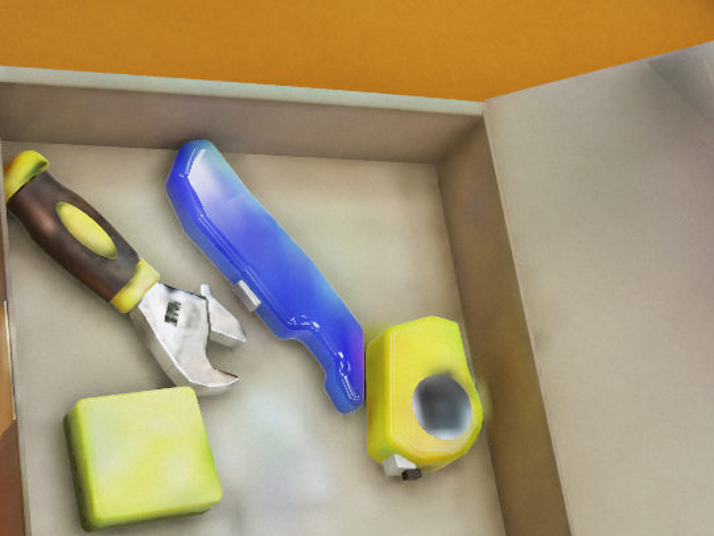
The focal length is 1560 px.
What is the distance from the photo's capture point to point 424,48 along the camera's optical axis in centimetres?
82.5

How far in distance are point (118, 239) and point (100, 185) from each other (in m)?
0.038

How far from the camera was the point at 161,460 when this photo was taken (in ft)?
2.122

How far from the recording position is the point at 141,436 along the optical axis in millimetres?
647

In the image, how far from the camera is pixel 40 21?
2.523 feet

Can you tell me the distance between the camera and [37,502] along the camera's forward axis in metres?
0.642

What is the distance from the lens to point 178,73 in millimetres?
759

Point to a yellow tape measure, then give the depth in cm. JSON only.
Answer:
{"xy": [424, 371], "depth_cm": 71.1}

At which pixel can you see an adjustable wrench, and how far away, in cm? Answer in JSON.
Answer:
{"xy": [78, 236], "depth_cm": 67.3}

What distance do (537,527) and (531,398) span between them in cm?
5.8

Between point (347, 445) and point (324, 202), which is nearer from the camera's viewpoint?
point (347, 445)

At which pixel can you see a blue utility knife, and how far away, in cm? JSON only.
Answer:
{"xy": [287, 284], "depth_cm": 70.7}

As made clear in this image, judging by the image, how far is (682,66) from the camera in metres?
0.742

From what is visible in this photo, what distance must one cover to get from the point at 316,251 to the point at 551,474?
153 mm

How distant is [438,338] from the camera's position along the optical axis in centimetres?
72.1

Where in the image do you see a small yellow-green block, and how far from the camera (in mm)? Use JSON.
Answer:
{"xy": [124, 485], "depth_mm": 636}

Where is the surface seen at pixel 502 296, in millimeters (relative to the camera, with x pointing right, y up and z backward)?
(68, -13, -734)

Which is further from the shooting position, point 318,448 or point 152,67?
point 152,67

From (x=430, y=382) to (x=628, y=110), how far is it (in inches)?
6.40

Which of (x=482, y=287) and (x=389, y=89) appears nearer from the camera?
(x=482, y=287)

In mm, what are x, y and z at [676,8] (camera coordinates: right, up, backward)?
(191, 155, -920)
